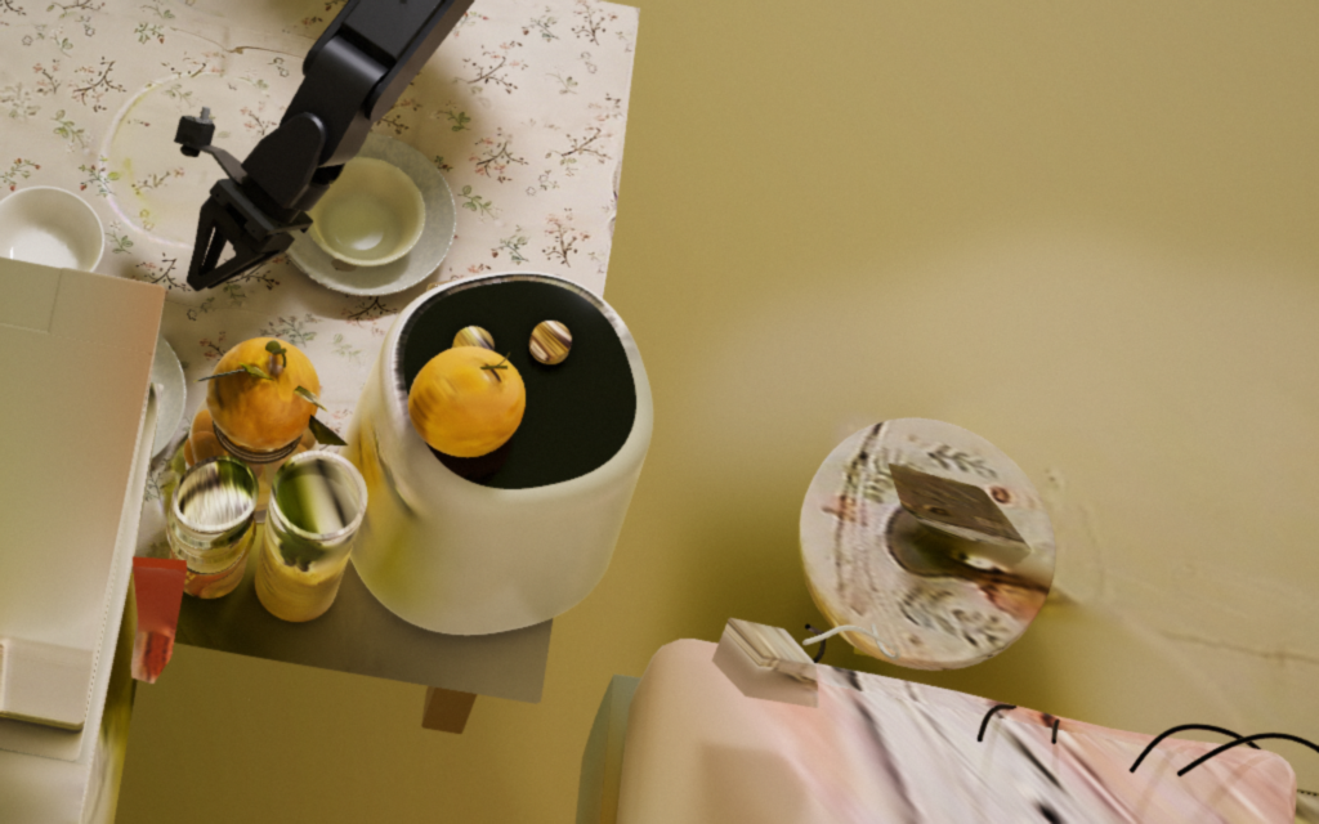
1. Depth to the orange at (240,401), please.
~10.9 ft
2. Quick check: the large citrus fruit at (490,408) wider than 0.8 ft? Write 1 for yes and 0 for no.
0
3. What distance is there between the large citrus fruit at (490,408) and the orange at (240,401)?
~0.9 ft
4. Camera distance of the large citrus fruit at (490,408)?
~10.4 ft
